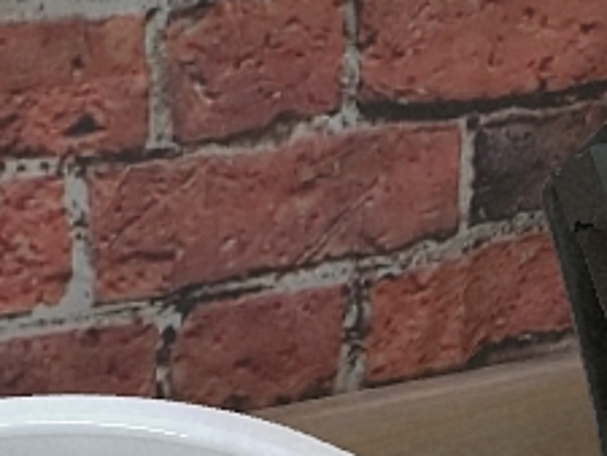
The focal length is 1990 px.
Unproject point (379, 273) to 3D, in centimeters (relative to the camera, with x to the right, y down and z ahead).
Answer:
(3.5, 2.1, 92.2)

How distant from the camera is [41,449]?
40.8cm

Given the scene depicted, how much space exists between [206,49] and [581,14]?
194 mm

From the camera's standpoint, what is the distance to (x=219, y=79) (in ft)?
2.813

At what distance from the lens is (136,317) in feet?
2.826

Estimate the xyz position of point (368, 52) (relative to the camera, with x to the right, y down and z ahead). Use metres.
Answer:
(0.029, -0.078, 0.895)

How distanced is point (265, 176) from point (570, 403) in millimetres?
185

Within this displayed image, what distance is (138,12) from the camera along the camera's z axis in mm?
829

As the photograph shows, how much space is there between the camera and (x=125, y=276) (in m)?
0.853

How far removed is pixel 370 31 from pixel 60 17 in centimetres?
15.4

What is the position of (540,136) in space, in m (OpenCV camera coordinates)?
(0.112, -0.043, 0.949)

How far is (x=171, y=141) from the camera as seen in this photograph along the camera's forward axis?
0.851 metres

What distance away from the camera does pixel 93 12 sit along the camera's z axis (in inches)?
32.14

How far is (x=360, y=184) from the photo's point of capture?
907 millimetres

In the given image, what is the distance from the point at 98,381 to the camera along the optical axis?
0.862 meters
